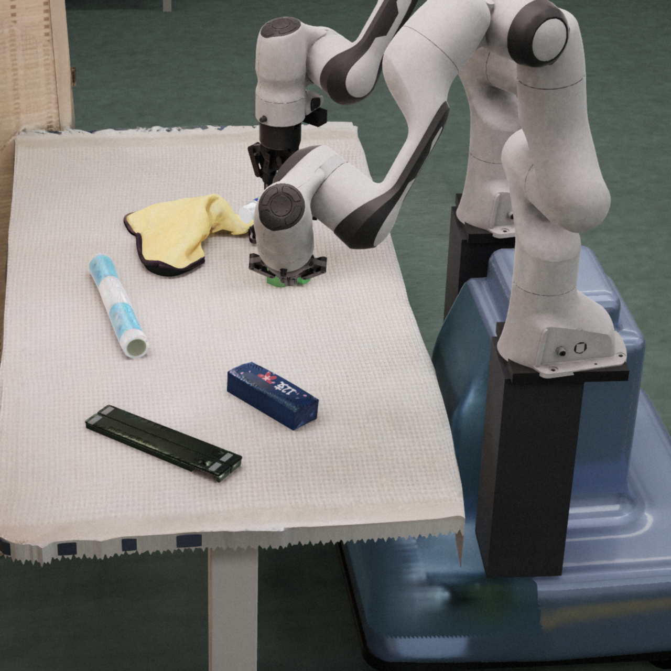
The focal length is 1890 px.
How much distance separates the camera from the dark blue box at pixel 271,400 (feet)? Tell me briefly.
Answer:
Close to 10.2 ft.
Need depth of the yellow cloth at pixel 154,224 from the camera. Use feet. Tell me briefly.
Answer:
About 11.9 ft from the camera.
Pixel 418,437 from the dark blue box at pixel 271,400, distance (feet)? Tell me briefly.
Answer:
~0.8 ft
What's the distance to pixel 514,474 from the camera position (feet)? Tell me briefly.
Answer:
Depth: 11.0 ft.
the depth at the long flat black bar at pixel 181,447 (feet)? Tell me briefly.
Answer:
9.9 ft.
